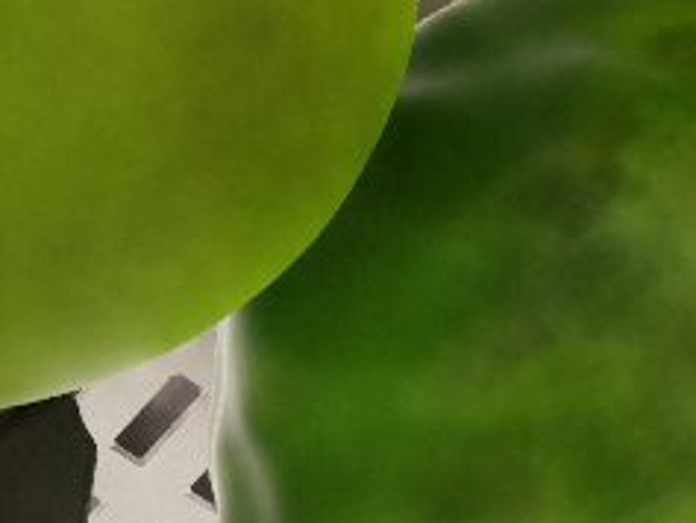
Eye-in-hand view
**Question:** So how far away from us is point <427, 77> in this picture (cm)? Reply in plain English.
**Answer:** In camera coordinates, point <427, 77> has a depth of 14.2 cm.

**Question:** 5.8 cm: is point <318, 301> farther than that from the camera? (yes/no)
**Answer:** yes

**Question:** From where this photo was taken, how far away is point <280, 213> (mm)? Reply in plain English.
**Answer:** In camera coordinates, point <280, 213> has a depth of 116 mm.

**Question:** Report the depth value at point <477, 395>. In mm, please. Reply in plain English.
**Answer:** In this image, the depth of point <477, 395> is roughly 128 mm.

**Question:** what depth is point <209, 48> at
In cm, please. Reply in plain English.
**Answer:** In camera coordinates, point <209, 48> has a depth of 10.1 cm.

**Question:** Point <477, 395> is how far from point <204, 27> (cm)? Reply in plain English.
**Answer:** The distance from point <204, 27> to point <477, 395> is 3.8 cm.

